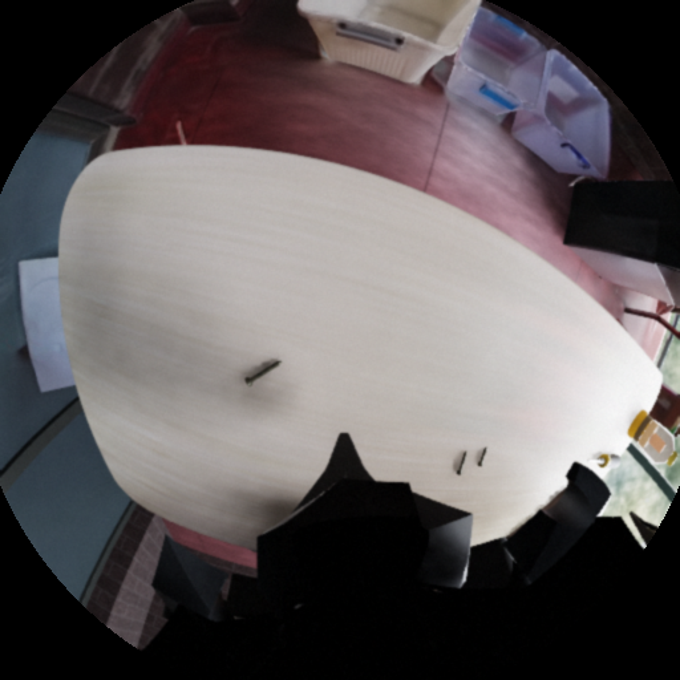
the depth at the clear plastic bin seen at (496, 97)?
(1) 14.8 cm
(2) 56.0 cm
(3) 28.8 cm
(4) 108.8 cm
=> (3) 28.8 cm
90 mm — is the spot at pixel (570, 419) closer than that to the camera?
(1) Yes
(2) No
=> (2) No
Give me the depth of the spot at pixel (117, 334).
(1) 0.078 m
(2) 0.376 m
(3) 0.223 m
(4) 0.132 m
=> (4) 0.132 m
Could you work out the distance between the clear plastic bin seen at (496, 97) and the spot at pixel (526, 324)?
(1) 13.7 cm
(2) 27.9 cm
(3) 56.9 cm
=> (3) 56.9 cm
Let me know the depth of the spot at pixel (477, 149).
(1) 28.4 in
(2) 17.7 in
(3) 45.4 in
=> (2) 17.7 in
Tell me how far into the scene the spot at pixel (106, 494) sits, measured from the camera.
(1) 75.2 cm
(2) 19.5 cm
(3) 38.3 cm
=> (1) 75.2 cm
